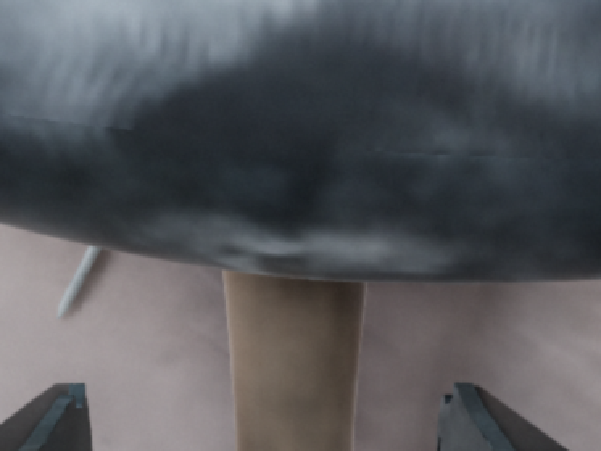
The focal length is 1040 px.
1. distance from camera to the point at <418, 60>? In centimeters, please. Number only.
10.0
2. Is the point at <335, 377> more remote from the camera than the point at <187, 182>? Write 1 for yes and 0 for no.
1
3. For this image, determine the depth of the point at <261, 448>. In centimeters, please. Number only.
15.6
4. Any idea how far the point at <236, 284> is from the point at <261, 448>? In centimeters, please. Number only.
3.0
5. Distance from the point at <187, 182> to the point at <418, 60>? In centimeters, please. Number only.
2.7
